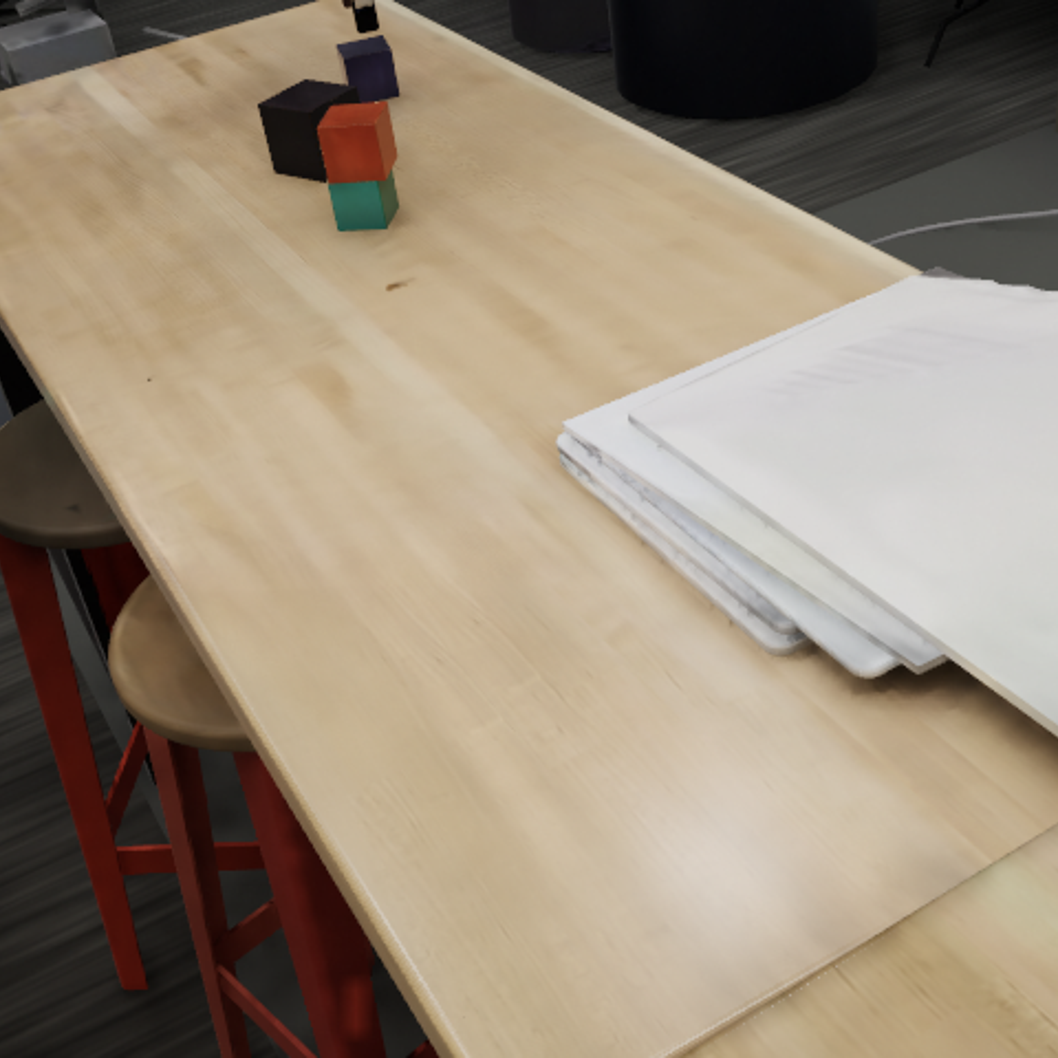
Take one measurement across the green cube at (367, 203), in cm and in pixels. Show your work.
True size: about 5.8 cm
Edges: (333, 211), (396, 197)
Size in pixels = sqrt((396 - 333)^2 + (211 - 197)^2) = 65 px
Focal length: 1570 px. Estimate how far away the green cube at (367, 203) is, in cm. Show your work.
Depth = focal length * true size / size in pixels = 1570 * 5.8 / 65 = 140.1 cm
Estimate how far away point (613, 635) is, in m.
0.863
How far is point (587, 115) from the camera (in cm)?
149.7
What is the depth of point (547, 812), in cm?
76.1
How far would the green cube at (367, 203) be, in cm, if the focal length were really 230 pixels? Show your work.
Depth = focal length * true size / size in pixels = 230 * 5.8 / 65 = 20.5 cm
